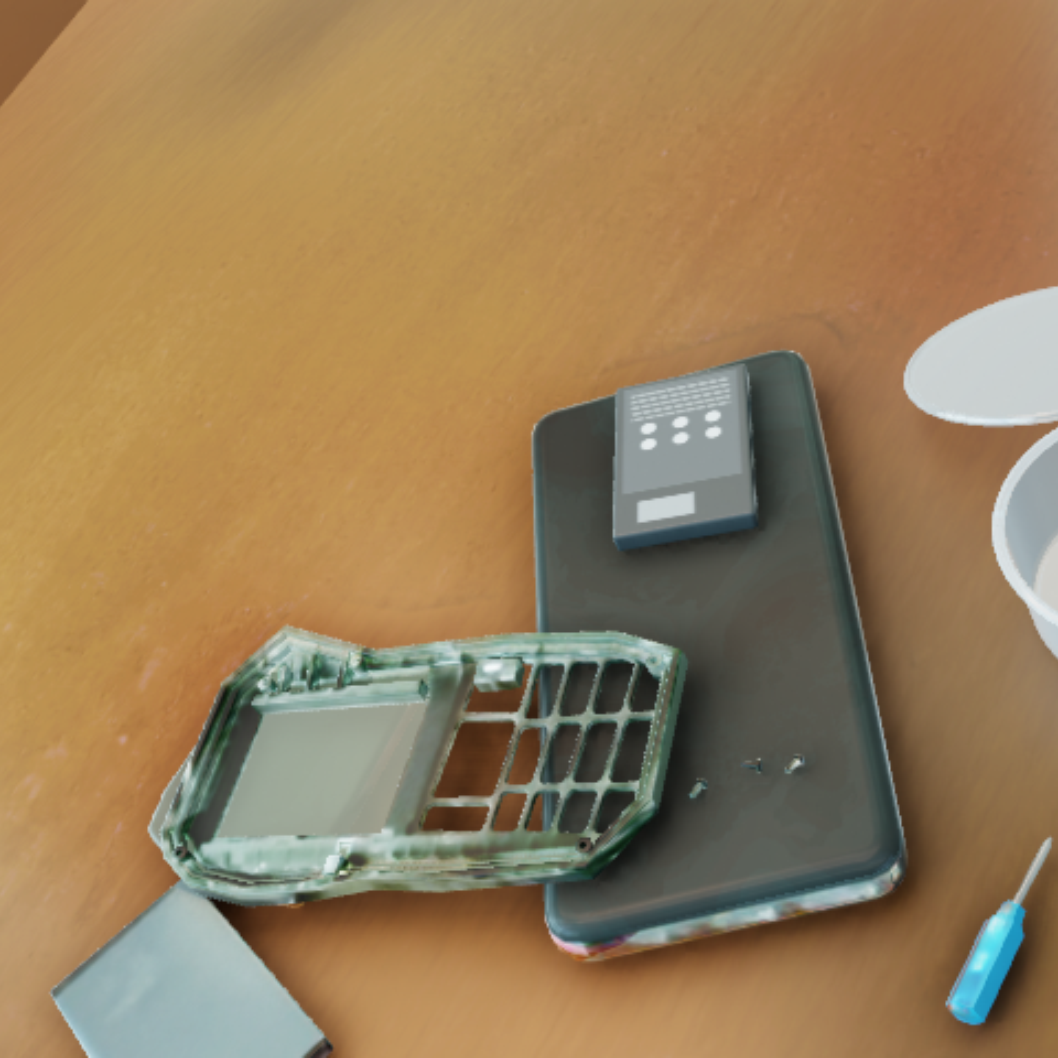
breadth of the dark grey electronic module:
3.5 cm
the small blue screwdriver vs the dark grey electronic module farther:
the dark grey electronic module
